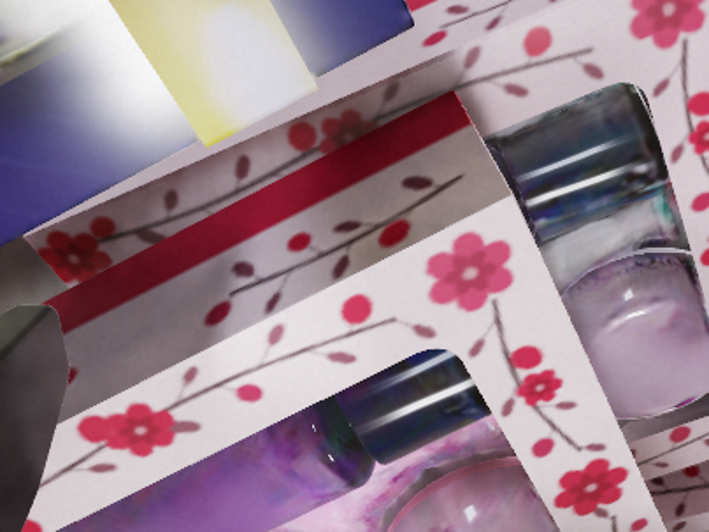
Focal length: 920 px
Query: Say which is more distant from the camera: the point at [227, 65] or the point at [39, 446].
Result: the point at [227, 65]
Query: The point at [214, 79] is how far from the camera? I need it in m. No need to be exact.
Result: 0.14 metres
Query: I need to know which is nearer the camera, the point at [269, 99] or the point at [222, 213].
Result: the point at [269, 99]
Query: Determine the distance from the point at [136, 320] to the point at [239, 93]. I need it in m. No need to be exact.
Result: 0.07 metres
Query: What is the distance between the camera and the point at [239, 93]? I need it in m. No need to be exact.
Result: 0.14 metres
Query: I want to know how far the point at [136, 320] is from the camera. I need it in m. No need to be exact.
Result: 0.19 metres
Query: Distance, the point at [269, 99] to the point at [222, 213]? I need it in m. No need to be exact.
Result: 0.07 metres
